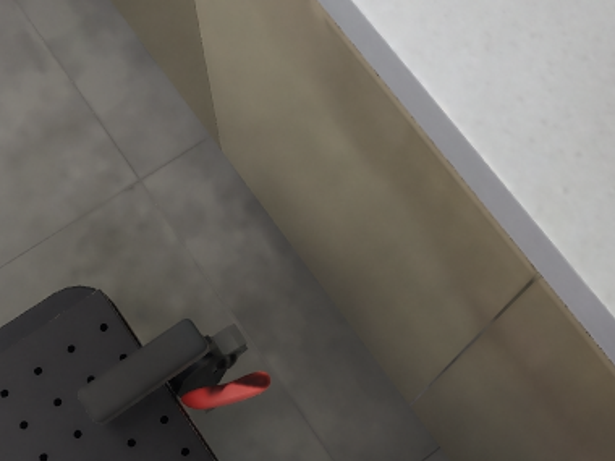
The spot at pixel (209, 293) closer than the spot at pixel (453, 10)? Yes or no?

no

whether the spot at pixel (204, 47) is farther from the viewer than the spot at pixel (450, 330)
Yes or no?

yes

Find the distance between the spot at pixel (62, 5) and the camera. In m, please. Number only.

1.54

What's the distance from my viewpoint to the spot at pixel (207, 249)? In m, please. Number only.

1.41

